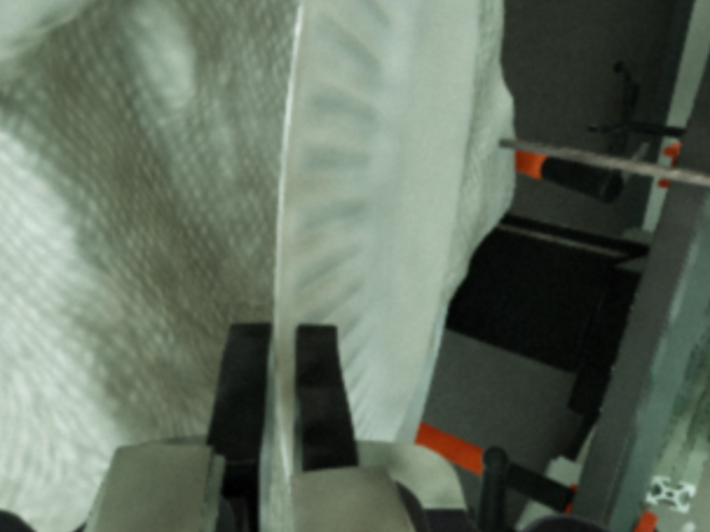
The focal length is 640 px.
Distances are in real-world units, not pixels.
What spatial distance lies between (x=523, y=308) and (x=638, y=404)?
0.425 feet

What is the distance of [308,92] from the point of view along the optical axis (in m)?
0.096

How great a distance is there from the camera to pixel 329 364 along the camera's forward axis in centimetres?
9.4

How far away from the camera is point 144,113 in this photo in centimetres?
15.9

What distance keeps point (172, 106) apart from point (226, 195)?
3.9 centimetres

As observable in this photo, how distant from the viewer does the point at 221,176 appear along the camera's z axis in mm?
191

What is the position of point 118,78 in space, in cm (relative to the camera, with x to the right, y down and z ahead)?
(-5.6, -4.4, 14.7)

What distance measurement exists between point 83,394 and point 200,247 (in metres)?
0.070

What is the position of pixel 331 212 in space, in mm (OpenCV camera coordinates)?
(-4, -9, 108)

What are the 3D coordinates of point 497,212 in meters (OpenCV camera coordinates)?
(0.085, -0.033, 0.399)

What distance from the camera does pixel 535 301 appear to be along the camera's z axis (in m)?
0.474

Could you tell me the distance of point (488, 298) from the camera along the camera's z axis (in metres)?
0.491

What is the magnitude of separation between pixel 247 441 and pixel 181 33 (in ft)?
0.363

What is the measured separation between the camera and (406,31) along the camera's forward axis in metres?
0.123

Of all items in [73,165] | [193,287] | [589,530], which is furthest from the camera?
[193,287]

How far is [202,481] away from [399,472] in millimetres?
30

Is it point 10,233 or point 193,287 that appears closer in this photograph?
point 10,233

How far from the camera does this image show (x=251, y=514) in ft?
0.245

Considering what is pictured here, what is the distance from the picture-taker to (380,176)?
123 millimetres

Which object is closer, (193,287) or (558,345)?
(193,287)

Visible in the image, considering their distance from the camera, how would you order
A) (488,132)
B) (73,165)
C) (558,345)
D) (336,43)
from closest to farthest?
(336,43) < (73,165) < (488,132) < (558,345)

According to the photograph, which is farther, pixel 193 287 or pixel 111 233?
pixel 193 287

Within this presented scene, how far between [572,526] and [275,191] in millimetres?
162
